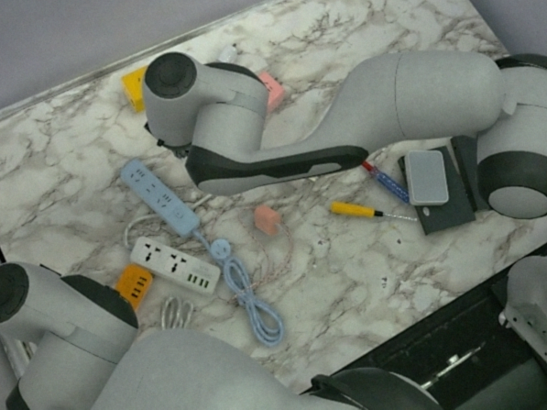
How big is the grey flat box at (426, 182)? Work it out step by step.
Actual size ≈ 10.8 cm
Opposite edges: (422, 150), (429, 205)
Apparent size = √((429 − 422)² + (205 − 150)²) = 55 px
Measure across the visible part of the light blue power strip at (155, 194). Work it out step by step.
Actual size ≈ 19.1 cm
Opposite edges: (125, 166), (200, 236)
Apparent size = √((200 − 125)² + (236 − 166)²) = 103 px
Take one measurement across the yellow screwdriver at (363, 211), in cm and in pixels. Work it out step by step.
Actual size ≈ 17.0 cm
Opposite edges: (330, 206), (416, 220)
Apparent size = √((416 − 330)² + (220 − 206)²) = 87 px
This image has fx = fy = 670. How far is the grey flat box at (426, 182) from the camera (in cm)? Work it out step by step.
Distance = focal length × actual size ÷ apparent size = 670 × 10.8 ÷ 55 = 131.6 cm
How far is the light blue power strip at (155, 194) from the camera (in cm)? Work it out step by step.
Distance = focal length × actual size ÷ apparent size = 670 × 19.1 ÷ 103 = 124.2 cm
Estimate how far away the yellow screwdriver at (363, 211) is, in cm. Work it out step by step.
Distance = focal length × actual size ÷ apparent size = 670 × 17.0 ÷ 87 = 130.9 cm
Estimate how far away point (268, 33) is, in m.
1.402
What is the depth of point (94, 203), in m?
1.227
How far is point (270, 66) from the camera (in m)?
1.374
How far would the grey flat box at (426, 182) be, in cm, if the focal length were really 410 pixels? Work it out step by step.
Distance = focal length × actual size ÷ apparent size = 410 × 10.8 ÷ 55 = 80.5 cm
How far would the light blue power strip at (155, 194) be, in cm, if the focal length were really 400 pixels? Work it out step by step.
Distance = focal length × actual size ÷ apparent size = 400 × 19.1 ÷ 103 = 74.2 cm
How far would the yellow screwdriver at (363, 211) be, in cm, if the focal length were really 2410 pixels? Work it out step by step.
Distance = focal length × actual size ÷ apparent size = 2410 × 17.0 ÷ 87 = 470.9 cm
